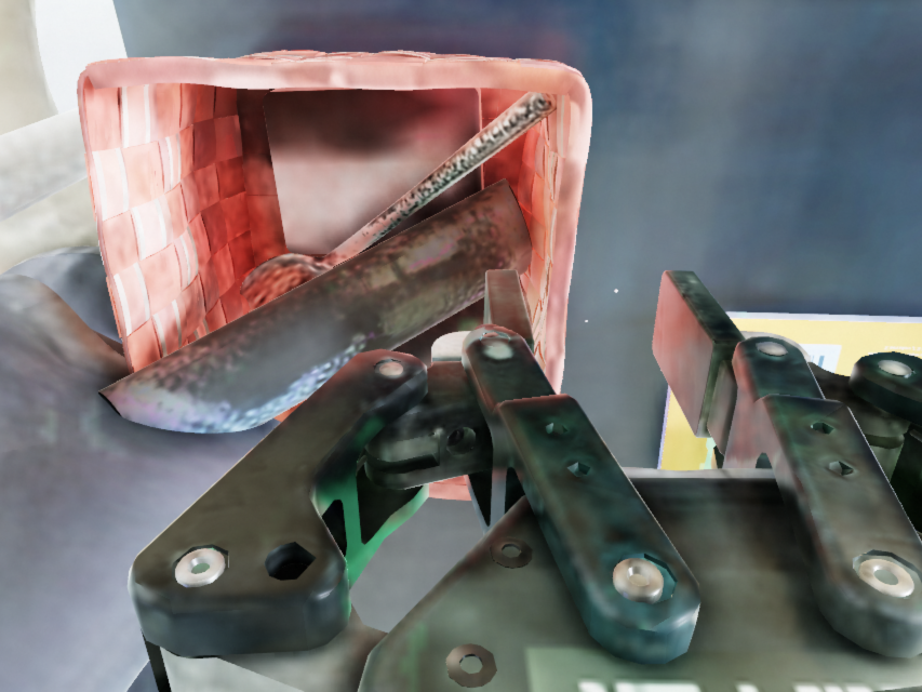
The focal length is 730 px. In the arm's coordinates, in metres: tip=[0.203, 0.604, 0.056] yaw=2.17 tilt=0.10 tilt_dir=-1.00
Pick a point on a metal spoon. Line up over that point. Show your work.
Metal spoon: pixel (504, 129)
Spot straight below the gripper: (568, 177)
Offset right in the image: about -0.022 m
Offset up in the image: about 0.027 m
Image right, in the arm's axes = (cos(yaw), sin(yaw)) = (cos(2.17), sin(2.17)) = (-0.564, 0.826)
Image up, in the arm's axes = (-sin(yaw), cos(yaw)) = (-0.826, -0.564)
Move = offset right * image right + offset up * image up = -0.022 * (-0.564, 0.826) + 0.027 * (-0.826, -0.564) = (-0.010, -0.033) m
Goal = tip + move = (0.203, 0.604) + (-0.010, -0.033) = (0.193, 0.571) m
Length of the move = sqrt((-0.010)^2 + (-0.033)^2) = 0.034 m
Lined up before moving (within 0.02 m)? 0.034 >= 0.02, so no
